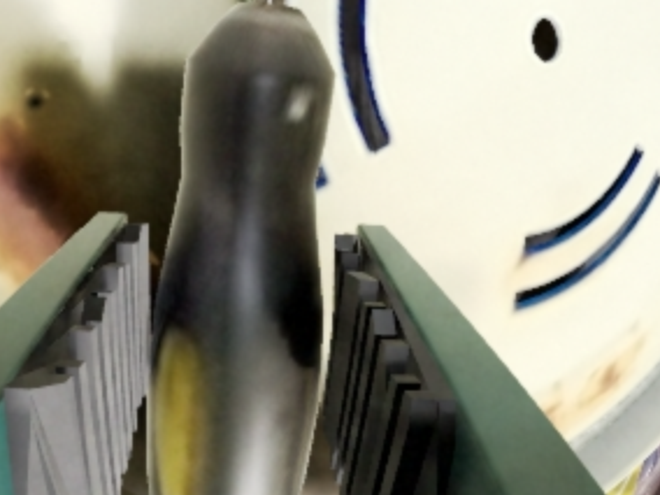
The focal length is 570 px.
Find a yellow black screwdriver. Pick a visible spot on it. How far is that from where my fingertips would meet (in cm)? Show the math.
Where the fingertips would meet: pixel (238, 300), depth ≈ 8.2 cm
Yellow black screwdriver: pixel (235, 461), depth ≈ 7.9 cm
Forward = object depth - fingertip depth = 7.9 - 8.2 = -0.3 cm
Right of the fingertips ≈ 0.0 cm
Down from the fingertips ≈ 2.3 cm
Straight-line distance = √(forward² + right² + down²) = √((-0.3)² + 0.0² + 2.3²) = 2.3 cm
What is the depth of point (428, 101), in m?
0.101
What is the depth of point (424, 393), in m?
0.040
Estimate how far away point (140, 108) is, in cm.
8.7
